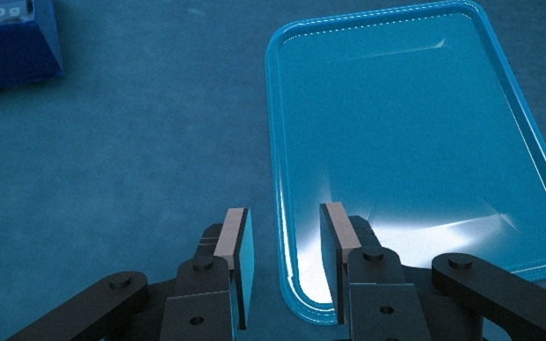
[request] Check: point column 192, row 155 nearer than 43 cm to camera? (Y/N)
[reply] Y
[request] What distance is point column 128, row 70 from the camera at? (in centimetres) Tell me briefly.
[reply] About 22.8 cm.
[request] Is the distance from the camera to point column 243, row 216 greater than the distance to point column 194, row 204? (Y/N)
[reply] N
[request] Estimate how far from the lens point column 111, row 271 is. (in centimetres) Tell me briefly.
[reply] About 18.7 cm from the camera.
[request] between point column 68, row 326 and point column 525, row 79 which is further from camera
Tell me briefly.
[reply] Point column 525, row 79 lies farther out.
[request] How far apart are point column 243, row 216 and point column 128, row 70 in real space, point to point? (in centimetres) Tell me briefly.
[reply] Close to 12.0 cm.
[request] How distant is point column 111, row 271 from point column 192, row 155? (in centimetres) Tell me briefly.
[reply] Estimated: 5.8 cm.
